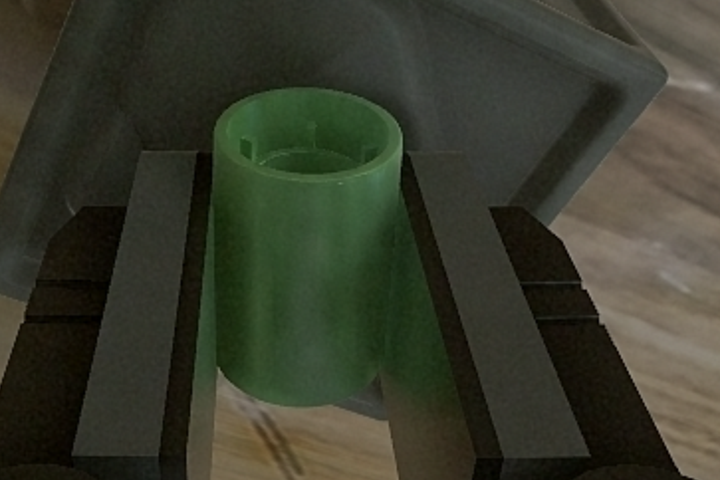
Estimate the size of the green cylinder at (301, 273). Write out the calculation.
Physical span ~ 2.8 cm
Endpoints: (295, 406), (311, 87)
Span in pixels = sqrt((311 - 295)**2 + (406 - 87)**2) = 319 px
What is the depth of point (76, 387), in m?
0.062
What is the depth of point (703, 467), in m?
0.199
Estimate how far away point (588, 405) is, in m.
0.061
